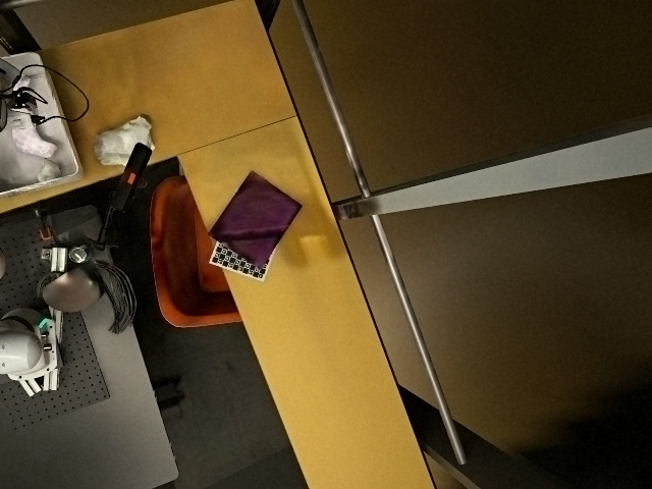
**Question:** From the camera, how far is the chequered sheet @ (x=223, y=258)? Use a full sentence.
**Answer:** The distance between the camera and the chequered sheet @ (x=223, y=258) comes out to 1.85 meters.

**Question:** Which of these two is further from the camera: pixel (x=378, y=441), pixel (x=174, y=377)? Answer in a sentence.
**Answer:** In terms of distance to the camera, between pixel (x=378, y=441) and pixel (x=174, y=377) the larger belongs to pixel (x=174, y=377).

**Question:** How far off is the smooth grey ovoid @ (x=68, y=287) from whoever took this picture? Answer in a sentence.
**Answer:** The camera sees the smooth grey ovoid @ (x=68, y=287) at a depth of 1.61 meters.

